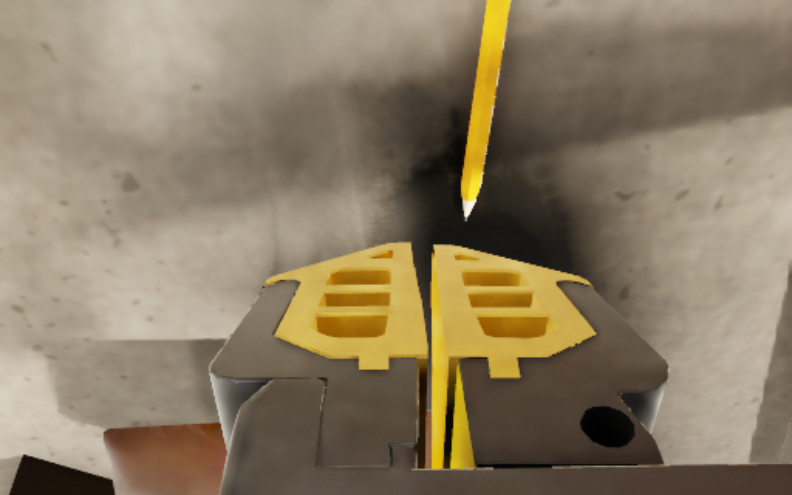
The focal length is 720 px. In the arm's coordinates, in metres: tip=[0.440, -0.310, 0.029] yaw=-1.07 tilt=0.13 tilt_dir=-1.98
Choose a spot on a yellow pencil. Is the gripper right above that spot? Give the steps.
Yellow pencil: at (480, 143)
Where the gripper would land: (387, 60)
Error right in the picture ≈ 0.031 m
Error up in the picture ≈ -0.027 m
Picture right, in the arm's axes = (cos(yaw), sin(yaw)) = (cos(-1.07), sin(-1.07)) = (0.480, -0.877)
Picture up, in the arm's axes = (-sin(yaw), cos(yaw)) = (0.877, 0.480)
Move = error right × picture right + error up × picture up = 0.031 × (0.480, -0.877) + (-0.027) × (0.877, 0.480) = (-0.009, -0.040) m
Target = tip + move = (0.440, -0.310) + (-0.009, -0.040) = (0.431, -0.350) m
Length of the move = √((-0.009)² + (-0.040)²) = 0.041 m
Lined up (within 0.02 m)? 0.041 ≥ 0.02, so no
